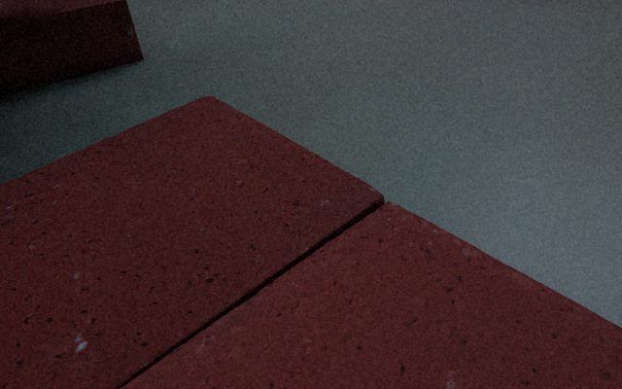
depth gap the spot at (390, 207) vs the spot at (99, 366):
1.6 in
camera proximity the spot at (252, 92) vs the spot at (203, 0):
the spot at (252, 92)
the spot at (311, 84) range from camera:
14.1 in
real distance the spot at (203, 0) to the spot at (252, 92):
9.2 in
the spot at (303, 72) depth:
14.7 in
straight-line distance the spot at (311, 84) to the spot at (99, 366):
10.5 in
